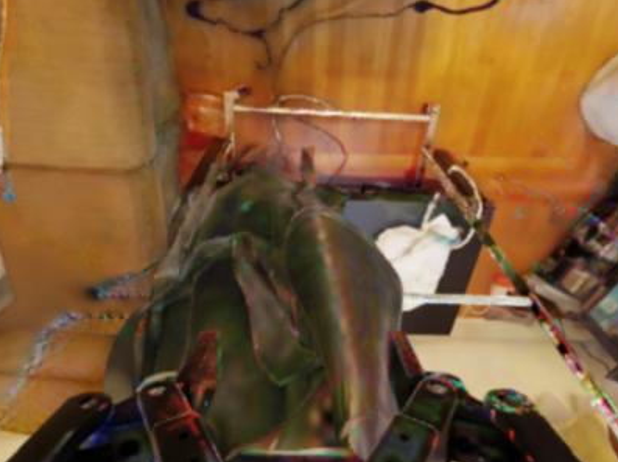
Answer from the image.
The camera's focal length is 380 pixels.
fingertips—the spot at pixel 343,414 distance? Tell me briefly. Around 6.8 inches, I'd say.
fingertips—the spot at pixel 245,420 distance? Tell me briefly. Around 10.8 inches, I'd say.
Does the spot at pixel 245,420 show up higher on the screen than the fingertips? No.
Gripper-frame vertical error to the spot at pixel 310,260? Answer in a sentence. It's 1.9 inches down.
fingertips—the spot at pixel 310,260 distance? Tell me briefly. Around 10.8 inches, I'd say.
